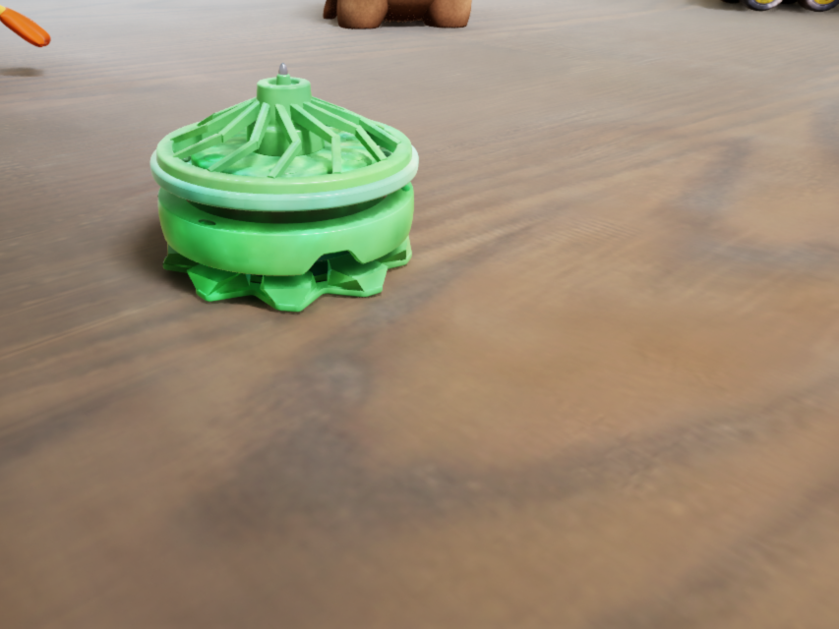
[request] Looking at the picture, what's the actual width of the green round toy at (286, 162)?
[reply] 0.05 meters
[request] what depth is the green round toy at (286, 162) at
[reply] 0.13 meters
